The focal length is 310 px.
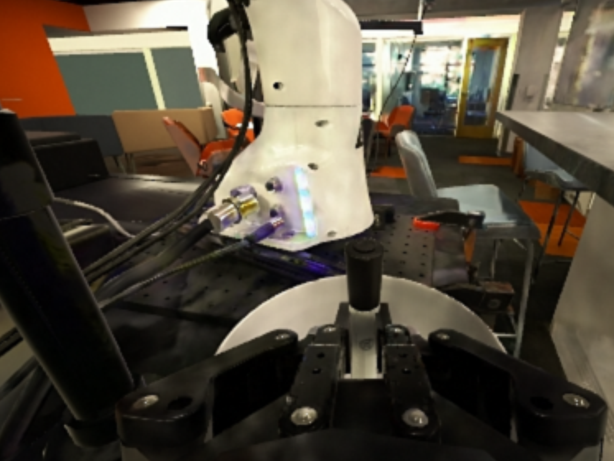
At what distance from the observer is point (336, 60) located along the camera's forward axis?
0.969 feet

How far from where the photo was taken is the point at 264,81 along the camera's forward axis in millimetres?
332

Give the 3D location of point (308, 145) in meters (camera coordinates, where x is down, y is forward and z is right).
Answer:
(-0.087, 0.324, 0.011)

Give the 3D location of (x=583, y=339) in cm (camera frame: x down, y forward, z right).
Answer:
(40.8, 92.6, 103.8)

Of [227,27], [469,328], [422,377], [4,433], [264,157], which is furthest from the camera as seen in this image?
[227,27]

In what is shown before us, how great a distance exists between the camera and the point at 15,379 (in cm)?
23.3

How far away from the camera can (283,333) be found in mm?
128

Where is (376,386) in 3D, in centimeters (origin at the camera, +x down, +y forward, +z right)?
(4.7, 8.8, 2.3)

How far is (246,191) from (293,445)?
13.02 inches

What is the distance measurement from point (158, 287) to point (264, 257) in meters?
0.12

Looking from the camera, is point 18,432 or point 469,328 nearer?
point 469,328

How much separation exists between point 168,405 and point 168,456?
0.01 meters

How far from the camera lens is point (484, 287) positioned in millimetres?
247

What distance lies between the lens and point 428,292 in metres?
0.22

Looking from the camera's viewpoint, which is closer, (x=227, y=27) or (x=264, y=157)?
(x=264, y=157)

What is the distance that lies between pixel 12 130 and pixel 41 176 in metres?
0.02

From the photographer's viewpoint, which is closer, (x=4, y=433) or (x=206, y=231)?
(x=4, y=433)

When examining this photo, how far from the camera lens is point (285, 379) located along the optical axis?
0.401ft

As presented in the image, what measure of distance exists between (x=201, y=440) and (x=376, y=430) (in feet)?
0.15

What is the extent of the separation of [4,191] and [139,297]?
229 mm

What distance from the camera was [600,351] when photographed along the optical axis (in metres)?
0.82

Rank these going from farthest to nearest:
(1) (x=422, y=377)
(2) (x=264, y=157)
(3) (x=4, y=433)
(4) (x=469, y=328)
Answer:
(2) (x=264, y=157)
(3) (x=4, y=433)
(4) (x=469, y=328)
(1) (x=422, y=377)

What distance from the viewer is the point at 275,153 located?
13.44 inches
